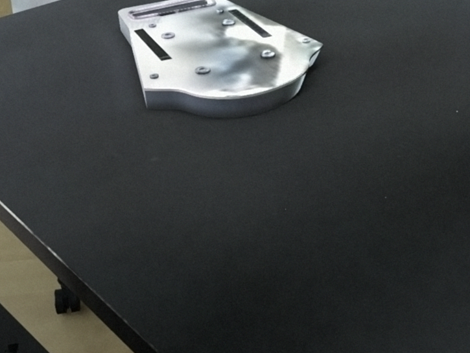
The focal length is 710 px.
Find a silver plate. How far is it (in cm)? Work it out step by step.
Position in the image: (220, 79)
Edges: (138, 70), (313, 38)
Size in pixels = √((313 - 138)² + (70 - 38)²) = 178 px
Actual size ≈ 18.0 cm
Distance from the camera = focal length · actual size / size in pixels = 710 · 18.0 / 178 = 71.8 cm
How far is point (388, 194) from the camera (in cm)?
52.5
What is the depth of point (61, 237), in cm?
50.3
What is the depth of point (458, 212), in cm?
50.2
